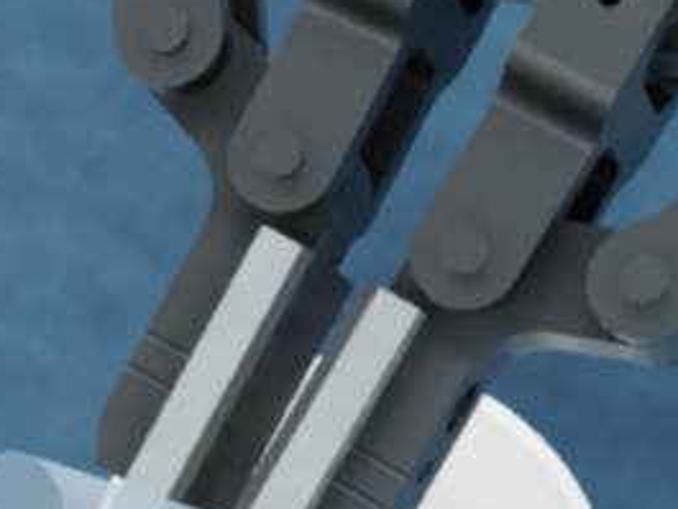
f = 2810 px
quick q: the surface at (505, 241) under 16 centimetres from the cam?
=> No.
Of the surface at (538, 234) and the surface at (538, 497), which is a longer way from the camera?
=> The surface at (538, 497).
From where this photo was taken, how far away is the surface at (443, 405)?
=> 29.6 centimetres.
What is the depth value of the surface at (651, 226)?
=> 29.0 centimetres.
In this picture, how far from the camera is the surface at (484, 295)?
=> 29.2 centimetres.
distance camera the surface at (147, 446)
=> 29.7 centimetres.
